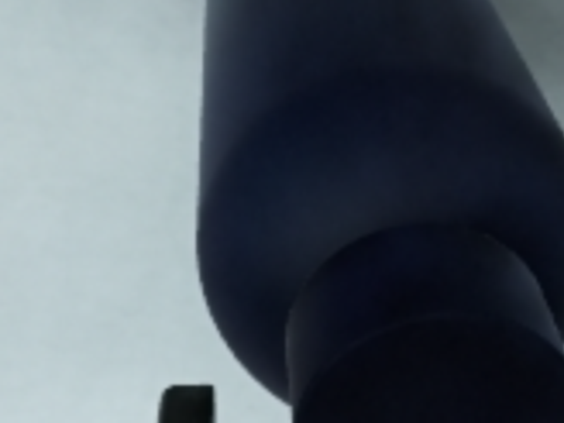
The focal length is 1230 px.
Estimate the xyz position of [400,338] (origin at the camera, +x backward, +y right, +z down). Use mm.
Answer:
(-173, 16, 18)

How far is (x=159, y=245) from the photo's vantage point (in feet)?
1.375

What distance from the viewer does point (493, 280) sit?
7.15 inches

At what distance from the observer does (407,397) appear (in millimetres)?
178

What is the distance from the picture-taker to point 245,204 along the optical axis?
207 millimetres

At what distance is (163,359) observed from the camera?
44.2cm

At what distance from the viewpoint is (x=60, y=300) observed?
0.428 m

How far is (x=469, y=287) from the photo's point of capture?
178 millimetres

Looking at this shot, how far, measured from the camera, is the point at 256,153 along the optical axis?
20.9 cm

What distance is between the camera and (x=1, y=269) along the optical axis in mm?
421
